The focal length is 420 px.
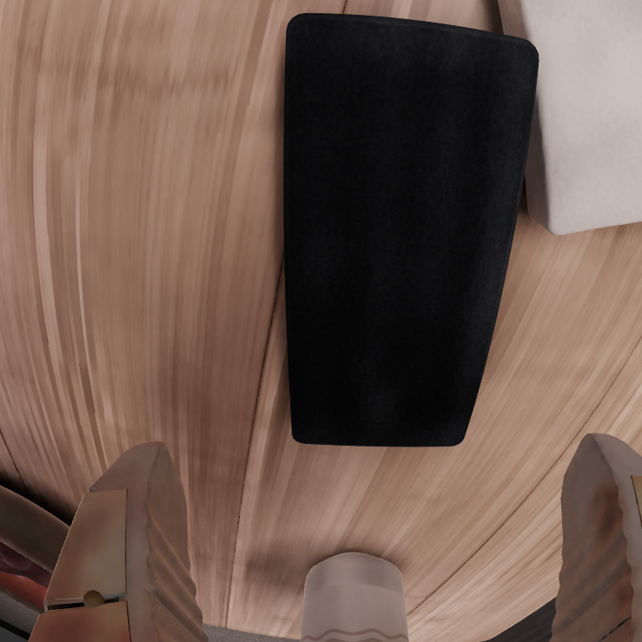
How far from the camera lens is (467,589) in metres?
0.273

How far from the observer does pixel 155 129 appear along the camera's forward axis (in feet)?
0.377

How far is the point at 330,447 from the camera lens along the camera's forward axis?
0.599 ft

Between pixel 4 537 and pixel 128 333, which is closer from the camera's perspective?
pixel 128 333

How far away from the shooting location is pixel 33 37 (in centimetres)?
9.7

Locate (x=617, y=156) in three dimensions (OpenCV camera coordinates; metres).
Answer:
(0.083, -0.045, 0.091)

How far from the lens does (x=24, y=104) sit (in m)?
0.109

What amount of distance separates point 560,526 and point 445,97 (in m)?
0.265

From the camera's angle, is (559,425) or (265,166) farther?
(559,425)

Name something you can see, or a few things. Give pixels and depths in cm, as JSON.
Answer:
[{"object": "black flat box", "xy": [363, 107], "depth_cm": 8.6}]

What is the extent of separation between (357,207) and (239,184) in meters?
0.045

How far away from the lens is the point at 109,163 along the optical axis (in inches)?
4.77

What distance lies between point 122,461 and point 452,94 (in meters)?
0.104

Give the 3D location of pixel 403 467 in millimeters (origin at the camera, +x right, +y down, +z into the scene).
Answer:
(38, 69, 188)

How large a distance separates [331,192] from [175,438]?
14.3cm

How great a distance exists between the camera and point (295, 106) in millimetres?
87

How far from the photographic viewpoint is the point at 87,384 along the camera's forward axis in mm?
174

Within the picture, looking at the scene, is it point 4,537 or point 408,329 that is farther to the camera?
point 4,537
